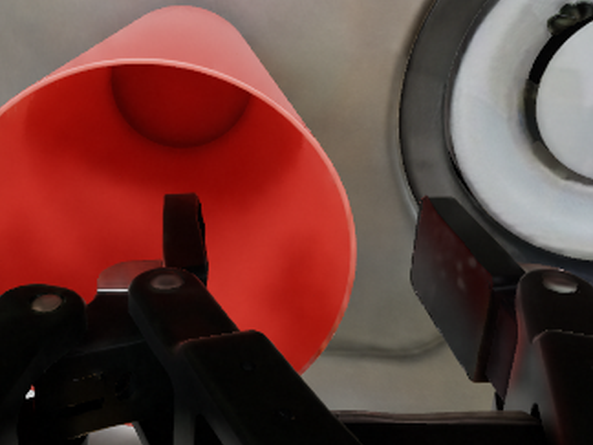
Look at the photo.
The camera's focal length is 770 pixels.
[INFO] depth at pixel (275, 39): 29.9cm
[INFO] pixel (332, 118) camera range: 31.5cm
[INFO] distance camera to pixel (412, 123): 32.7cm
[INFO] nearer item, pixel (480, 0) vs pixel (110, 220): pixel (110, 220)
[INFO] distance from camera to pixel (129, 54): 14.8cm
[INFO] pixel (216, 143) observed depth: 30.4cm
